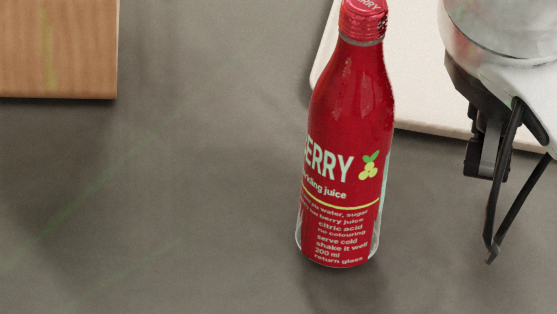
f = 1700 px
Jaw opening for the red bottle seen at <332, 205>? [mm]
Approx. 51 millimetres.

